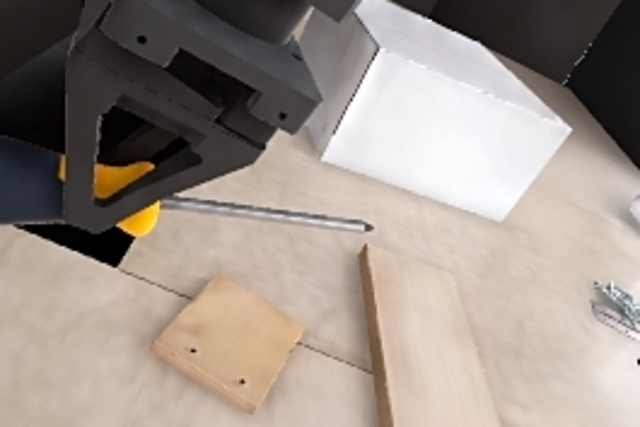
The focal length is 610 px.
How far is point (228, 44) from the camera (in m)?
0.169
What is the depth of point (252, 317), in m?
0.383
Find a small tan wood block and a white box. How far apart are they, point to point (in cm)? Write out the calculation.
Small tan wood block: pixel (233, 319), depth ≈ 37.4 cm
White box: pixel (457, 107), depth ≈ 60.0 cm
Offset across the image ≈ 24.9 cm
Depth offset = 60.0 − 37.4 = 22.6 cm
Total distance = √(offset across the image² + depth offset²) = √(24.9² + 22.6²) = 33.6 cm
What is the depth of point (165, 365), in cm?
33.5
